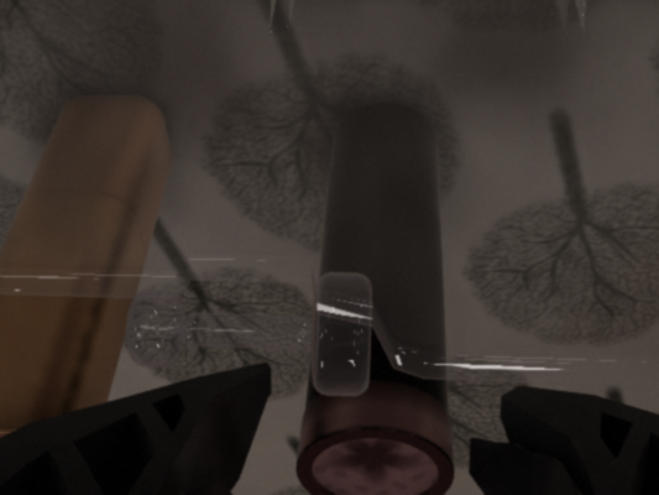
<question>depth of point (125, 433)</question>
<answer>97 mm.</answer>
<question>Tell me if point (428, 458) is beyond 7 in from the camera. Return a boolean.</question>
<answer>False</answer>
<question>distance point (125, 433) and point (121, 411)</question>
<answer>3 mm.</answer>
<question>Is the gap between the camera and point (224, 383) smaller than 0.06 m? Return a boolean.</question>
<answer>False</answer>
